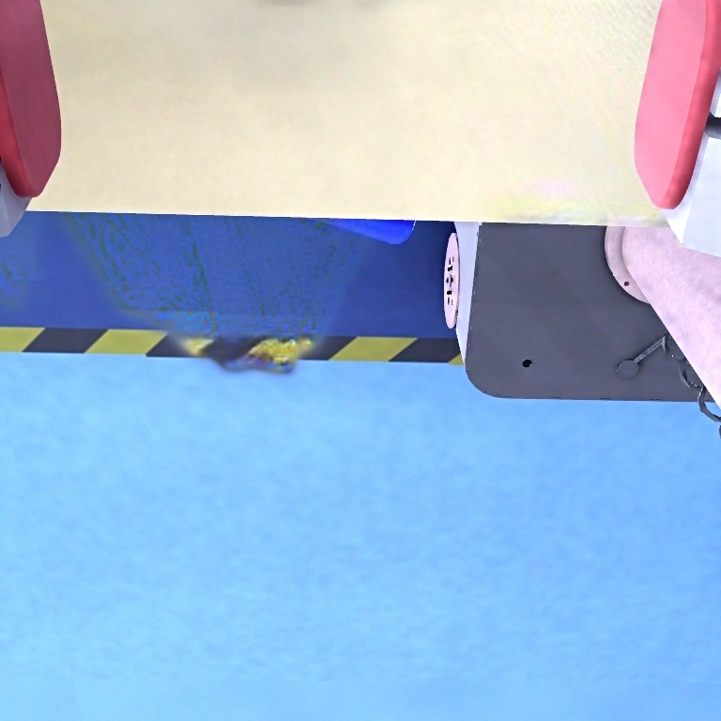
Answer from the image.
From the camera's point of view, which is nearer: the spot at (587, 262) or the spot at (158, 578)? The spot at (587, 262)
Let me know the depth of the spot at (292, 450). About 1.43 m
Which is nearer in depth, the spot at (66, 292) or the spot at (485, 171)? The spot at (485, 171)
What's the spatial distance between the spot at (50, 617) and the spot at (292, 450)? About 0.68 m
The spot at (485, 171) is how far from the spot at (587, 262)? About 0.68 m
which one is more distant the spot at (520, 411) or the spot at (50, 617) The spot at (50, 617)
